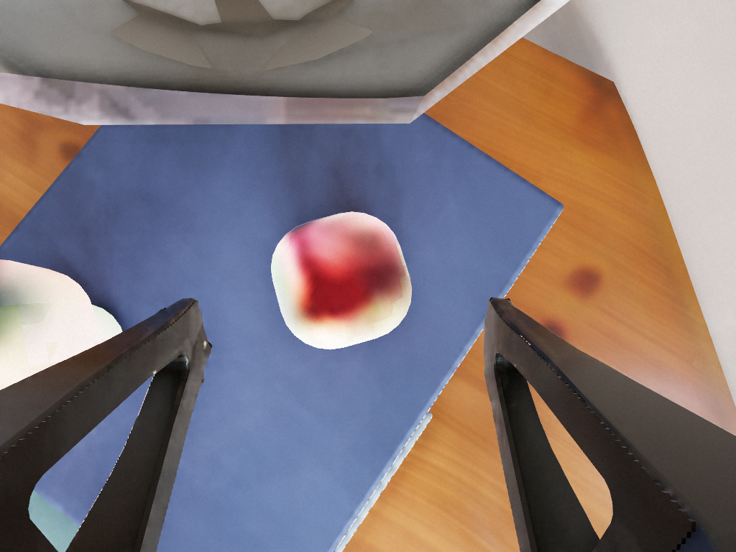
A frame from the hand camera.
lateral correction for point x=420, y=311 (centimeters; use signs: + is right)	+2.6
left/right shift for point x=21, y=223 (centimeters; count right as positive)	-12.7
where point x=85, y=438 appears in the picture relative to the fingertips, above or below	below
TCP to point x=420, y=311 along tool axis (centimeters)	4.3
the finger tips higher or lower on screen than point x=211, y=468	higher
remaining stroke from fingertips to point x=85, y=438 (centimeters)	1.1
